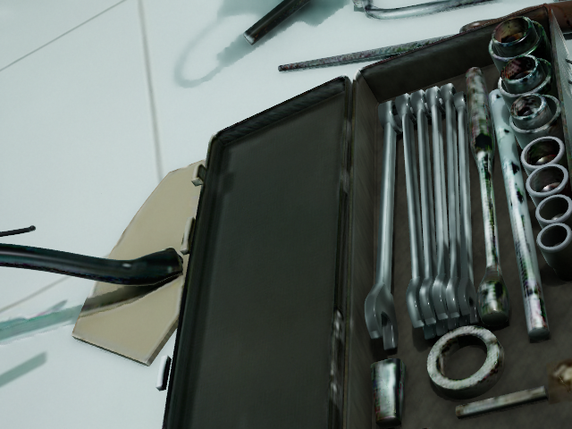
The combination wrench seen at (466, 302) is how far from the camera? Don't use digits.
Answer:
seventy-six centimetres
The spot at (335, 22) vs the long silver bar seen at (522, 223), which is nearer the lens?
Answer:
the long silver bar seen at (522, 223)
Distance from camera to the spot at (130, 332): does it exceed 200 centimetres?
Answer:
no
Depth reading at the spot at (162, 162)? Don't use digits.
Answer:
one hundred ten centimetres
Determine the distance from the long silver bar seen at (522, 223) to the combination wrench seen at (466, 302). Don't use digits.
Answer:
eight centimetres
